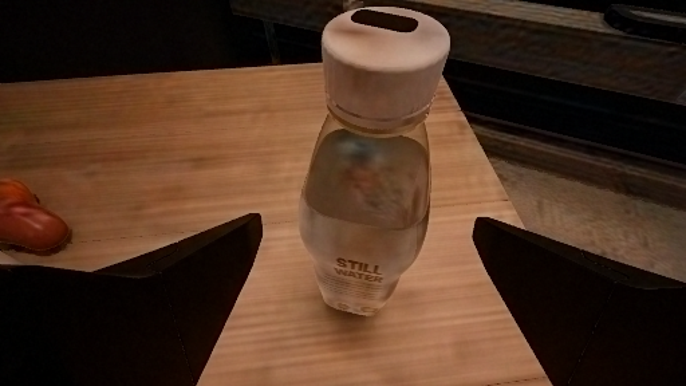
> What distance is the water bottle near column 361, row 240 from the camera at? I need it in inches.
around 4 inches
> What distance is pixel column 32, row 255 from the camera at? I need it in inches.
around 10 inches
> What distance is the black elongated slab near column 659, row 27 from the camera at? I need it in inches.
around 20 inches
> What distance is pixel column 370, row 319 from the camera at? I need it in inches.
around 9 inches
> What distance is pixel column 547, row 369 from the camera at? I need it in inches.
around 3 inches
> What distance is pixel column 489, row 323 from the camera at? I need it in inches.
around 9 inches
